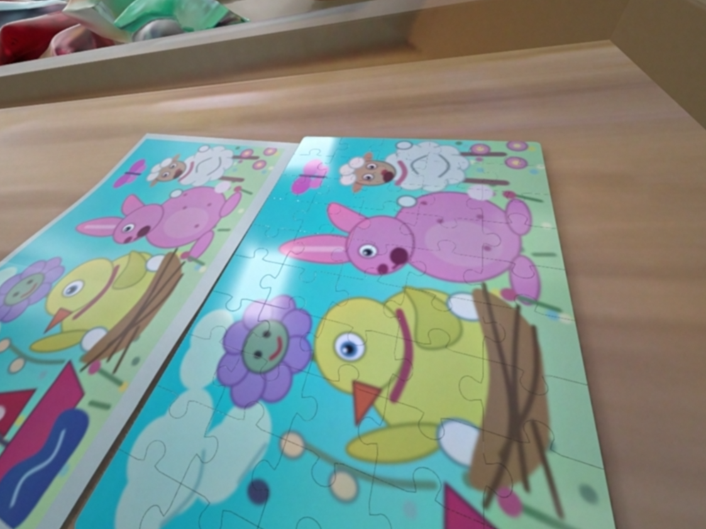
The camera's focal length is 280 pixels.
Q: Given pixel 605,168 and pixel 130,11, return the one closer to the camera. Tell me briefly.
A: Pixel 605,168 is closer.
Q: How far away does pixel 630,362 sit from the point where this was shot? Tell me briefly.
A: Maybe 6.6 cm.
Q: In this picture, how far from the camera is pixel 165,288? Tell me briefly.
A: Maybe 9.2 cm.
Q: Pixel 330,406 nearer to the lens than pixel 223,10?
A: yep
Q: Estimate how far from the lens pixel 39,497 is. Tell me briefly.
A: The camera is 5.9 cm from pixel 39,497.
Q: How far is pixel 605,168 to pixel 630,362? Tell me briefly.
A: Around 7.1 cm.
